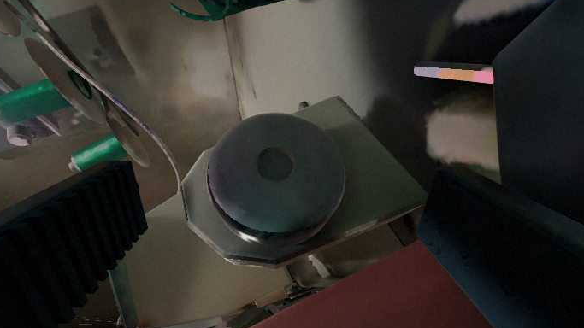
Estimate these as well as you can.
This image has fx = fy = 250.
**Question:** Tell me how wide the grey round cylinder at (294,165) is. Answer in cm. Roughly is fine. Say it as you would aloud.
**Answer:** seven centimetres

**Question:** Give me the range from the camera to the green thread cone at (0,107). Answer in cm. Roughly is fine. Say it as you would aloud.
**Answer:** thirty-two centimetres

